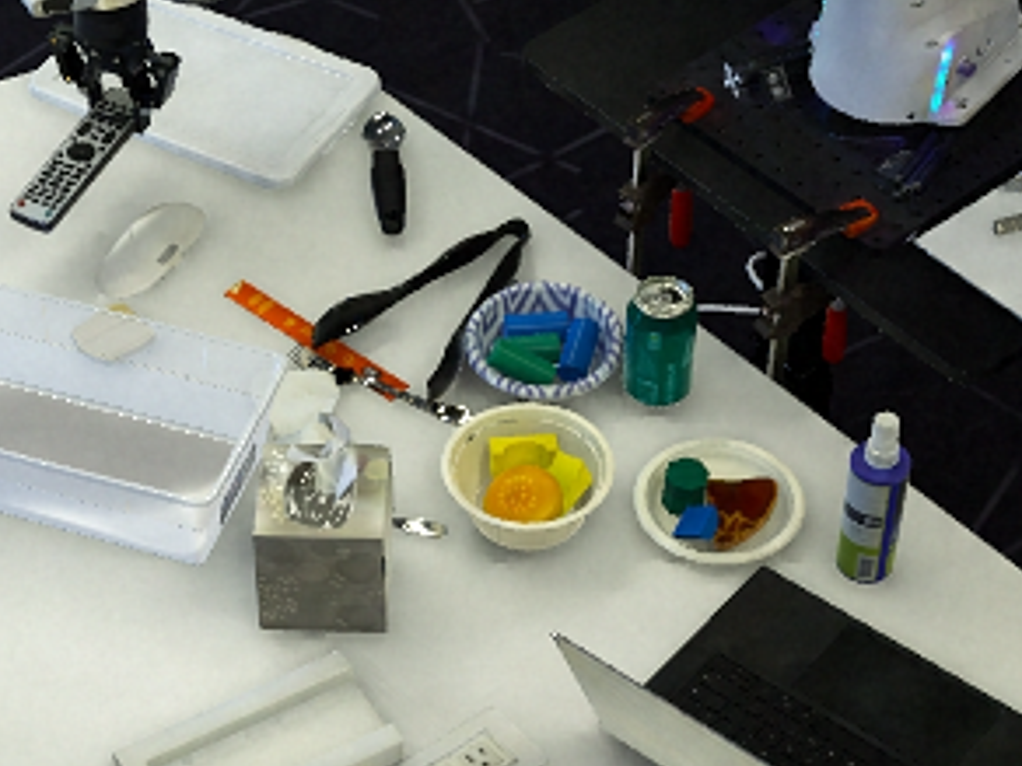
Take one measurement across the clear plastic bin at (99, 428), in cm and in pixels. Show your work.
Actual size ≈ 21.2 cm
Edges: (46, 524), (104, 307)
Size in pixels = sqrt((104 - 46)^2 + (524 - 307)^2) = 225 px
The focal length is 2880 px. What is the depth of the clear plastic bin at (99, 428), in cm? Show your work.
Distance from the camera = focal length * actual size / size in pixels = 2880 * 21.2 / 225 = 271.4 cm
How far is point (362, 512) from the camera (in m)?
2.472
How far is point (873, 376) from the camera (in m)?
3.733
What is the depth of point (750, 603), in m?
2.519
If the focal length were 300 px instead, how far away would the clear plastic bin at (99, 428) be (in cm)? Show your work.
Distance from the camera = focal length * actual size / size in pixels = 300 * 21.2 / 225 = 28.3 cm
